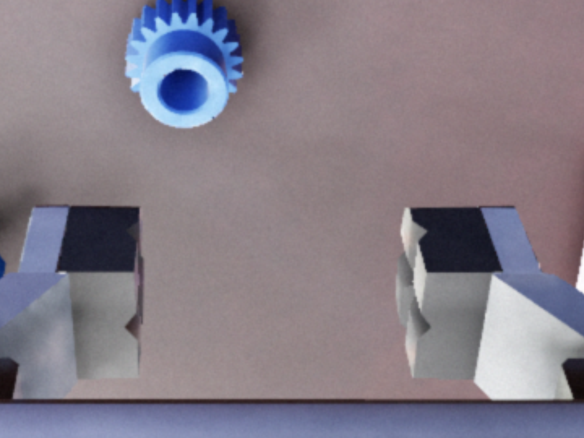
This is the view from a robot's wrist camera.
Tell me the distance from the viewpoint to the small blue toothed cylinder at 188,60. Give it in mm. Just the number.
203
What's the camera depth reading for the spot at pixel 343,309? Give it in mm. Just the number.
264
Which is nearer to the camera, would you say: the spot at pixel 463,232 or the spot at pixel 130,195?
spot at pixel 463,232
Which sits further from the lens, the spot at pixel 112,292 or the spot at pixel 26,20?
spot at pixel 26,20
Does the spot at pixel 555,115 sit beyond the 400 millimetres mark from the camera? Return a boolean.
False
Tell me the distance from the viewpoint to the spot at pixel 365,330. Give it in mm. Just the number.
268
